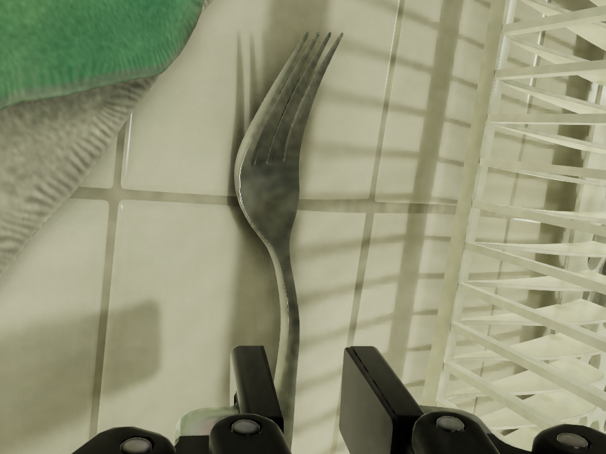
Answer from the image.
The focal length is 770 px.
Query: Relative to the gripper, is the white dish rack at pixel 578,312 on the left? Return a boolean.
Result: False
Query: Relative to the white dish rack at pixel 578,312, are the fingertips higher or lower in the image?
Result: Lower.
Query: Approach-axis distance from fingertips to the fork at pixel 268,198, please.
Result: 6.0 centimeters.
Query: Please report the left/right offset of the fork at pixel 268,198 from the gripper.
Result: Left: 0.1 centimeters.
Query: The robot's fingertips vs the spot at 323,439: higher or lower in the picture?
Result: Higher.
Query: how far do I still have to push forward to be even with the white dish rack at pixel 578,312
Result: 16.3 centimeters.
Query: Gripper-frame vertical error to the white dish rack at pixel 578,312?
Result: Down: 4.3 centimeters.
